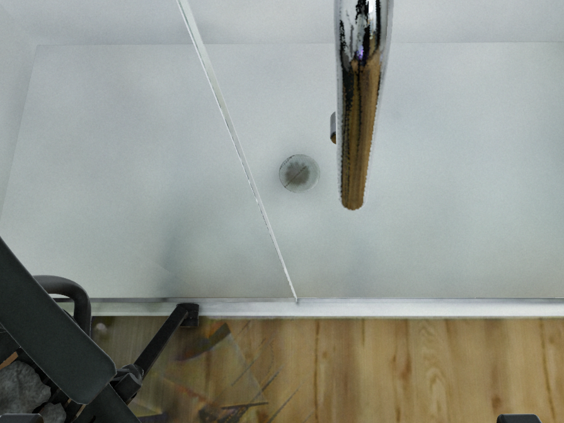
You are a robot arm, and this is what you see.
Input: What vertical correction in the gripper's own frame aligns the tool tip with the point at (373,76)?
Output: 71 mm up
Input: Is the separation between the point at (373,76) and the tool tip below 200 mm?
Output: yes
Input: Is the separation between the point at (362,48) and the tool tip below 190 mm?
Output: yes
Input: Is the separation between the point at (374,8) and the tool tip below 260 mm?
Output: yes
